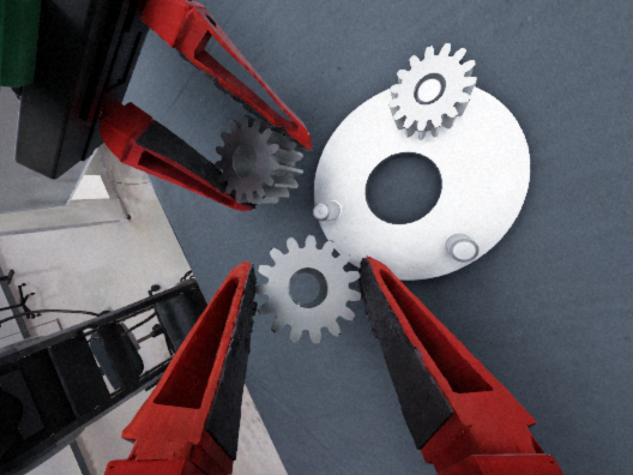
gripper has to go right for the silver carrier plate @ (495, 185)? Reply YES or NO. Answer: YES.
How far is the silver carrier plate beyond where the jaws currently end, along the gripper axis (mm)? Answer: 58
